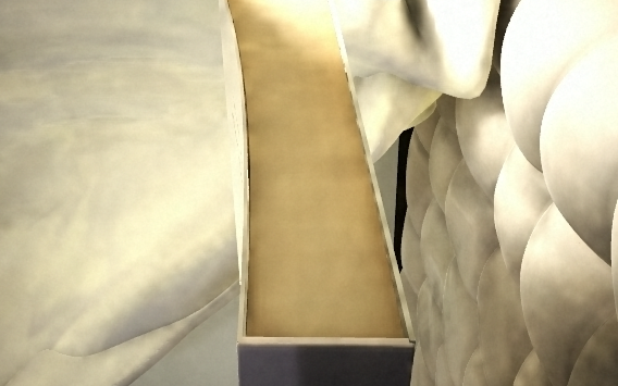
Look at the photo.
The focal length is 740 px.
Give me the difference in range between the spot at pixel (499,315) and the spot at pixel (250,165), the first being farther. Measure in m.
0.208m
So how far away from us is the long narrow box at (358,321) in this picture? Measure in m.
0.079m
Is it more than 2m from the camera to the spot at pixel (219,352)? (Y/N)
N
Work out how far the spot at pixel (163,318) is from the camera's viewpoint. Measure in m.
0.378m
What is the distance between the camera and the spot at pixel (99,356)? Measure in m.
0.399m
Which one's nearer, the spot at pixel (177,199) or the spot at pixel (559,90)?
the spot at pixel (559,90)
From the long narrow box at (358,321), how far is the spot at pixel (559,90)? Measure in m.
0.163m
